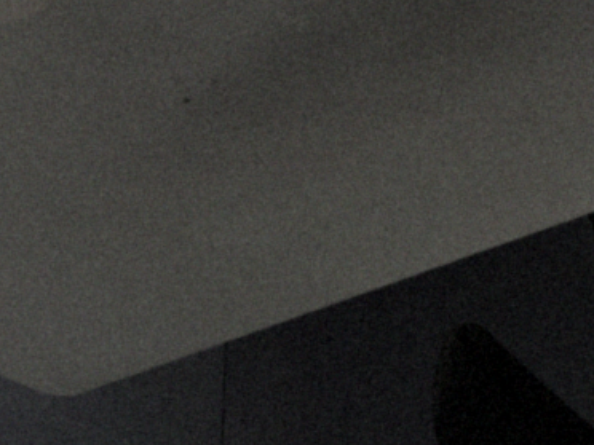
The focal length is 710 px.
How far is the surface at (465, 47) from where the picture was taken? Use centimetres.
Roughly 33.1 cm.
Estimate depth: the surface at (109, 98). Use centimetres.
Roughly 34.6 cm.
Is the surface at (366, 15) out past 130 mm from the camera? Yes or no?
Yes.
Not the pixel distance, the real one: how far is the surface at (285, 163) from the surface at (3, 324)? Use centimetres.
Roughly 29.2 cm.
